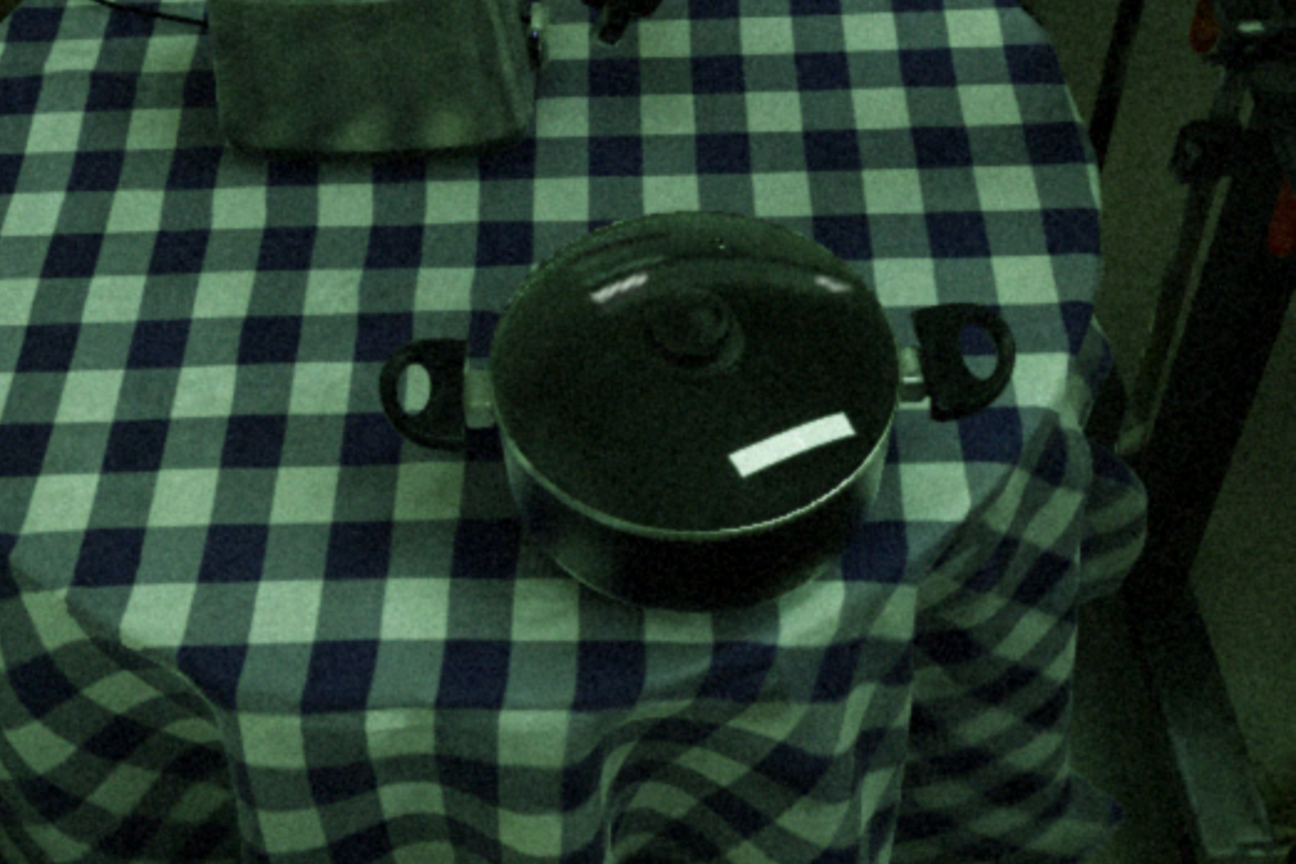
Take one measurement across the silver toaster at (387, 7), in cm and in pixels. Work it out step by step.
Actual size ≈ 25.5 cm
Endpoints: (206, 7), (545, 7)
Size in the image = 545 - 206 = 339 px
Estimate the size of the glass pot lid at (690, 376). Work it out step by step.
Actual size ≈ 24.4 cm
Endpoints: (489, 376), (901, 376)
Size in the image = 901 - 489 = 412 px
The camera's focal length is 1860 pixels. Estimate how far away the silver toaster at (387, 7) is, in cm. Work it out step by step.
Depth = focal length × actual size / size in the image = 1860 × 25.5 / 339 = 139.9 cm
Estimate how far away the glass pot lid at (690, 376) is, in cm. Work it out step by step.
Depth = focal length × actual size / size in the image = 1860 × 24.4 / 412 = 110.2 cm
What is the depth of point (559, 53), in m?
1.474
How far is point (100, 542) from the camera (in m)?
1.196
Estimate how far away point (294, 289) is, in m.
1.329
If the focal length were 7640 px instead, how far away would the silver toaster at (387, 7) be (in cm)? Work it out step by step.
Depth = focal length × actual size / size in the image = 7640 × 25.5 / 339 = 574.7 cm
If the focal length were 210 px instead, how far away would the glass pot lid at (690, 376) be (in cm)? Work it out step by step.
Depth = focal length × actual size / size in the image = 210 × 24.4 / 412 = 12.4 cm
